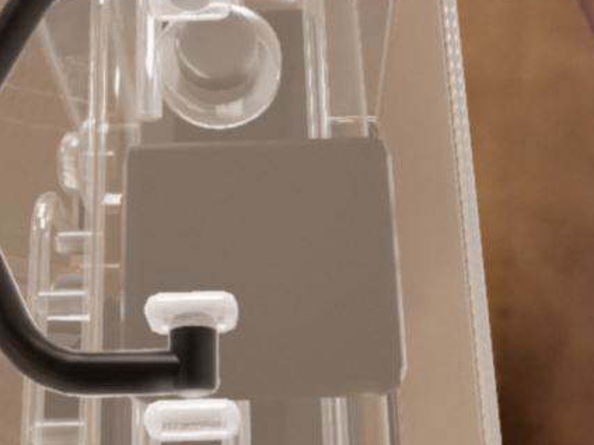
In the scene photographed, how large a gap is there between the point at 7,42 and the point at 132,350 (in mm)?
33

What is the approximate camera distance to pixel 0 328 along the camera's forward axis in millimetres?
92

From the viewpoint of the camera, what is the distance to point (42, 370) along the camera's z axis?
9.1 cm

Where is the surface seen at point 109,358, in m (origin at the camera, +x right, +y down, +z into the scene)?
(-0.016, 0.012, 0.092)

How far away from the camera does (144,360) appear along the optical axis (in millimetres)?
92

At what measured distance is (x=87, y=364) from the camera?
9.1cm

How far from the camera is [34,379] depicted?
9.2cm

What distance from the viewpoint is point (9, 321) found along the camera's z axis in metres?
0.09

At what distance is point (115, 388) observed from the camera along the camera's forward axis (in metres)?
0.09

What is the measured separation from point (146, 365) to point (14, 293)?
0.01m

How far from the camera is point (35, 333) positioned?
0.304 ft

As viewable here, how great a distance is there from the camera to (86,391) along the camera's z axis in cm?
9.1

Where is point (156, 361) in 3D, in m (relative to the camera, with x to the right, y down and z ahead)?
(-0.012, 0.012, 0.091)

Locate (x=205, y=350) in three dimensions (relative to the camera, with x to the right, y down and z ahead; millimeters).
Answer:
(-8, 11, 92)
